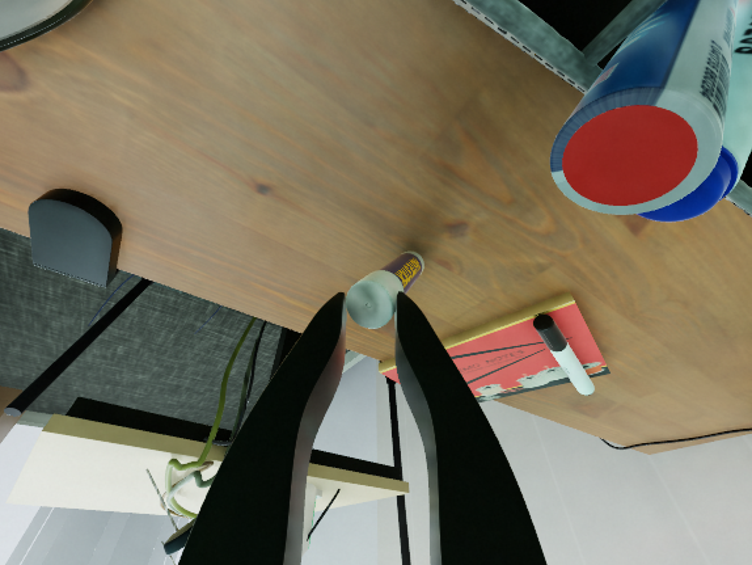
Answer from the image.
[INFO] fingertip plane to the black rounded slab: 5 centimetres.
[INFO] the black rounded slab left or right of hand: Left.
